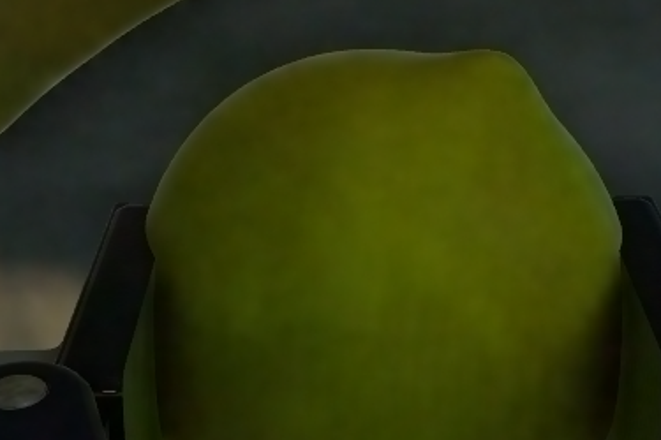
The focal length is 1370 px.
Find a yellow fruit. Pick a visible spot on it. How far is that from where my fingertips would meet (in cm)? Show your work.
Where the fingertips would meet: pixel (381, 273), depth ≈ 15.9 cm
Yellow fruit: pixel (342, 340), depth ≈ 12.4 cm
Forward = object depth - fingertip depth = 12.4 - 15.9 = -3.5 cm
Right of the fingertips ≈ -0.5 cm
Down from the fingertips ≈ 0.0 cm
Total distance = sqrt(forward^2 + right^2 + down^2) = sqrt((-3.5)^2 + (-0.5)^2 + 0.0^2) = 3.5 cm
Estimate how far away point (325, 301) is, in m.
0.124
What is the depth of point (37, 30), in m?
0.145
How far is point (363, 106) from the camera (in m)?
0.133
